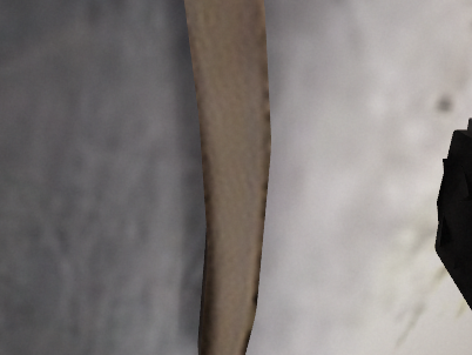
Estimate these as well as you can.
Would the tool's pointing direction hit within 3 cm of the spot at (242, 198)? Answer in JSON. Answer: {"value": true}
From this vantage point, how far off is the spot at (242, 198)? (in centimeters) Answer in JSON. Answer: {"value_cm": 10.3}
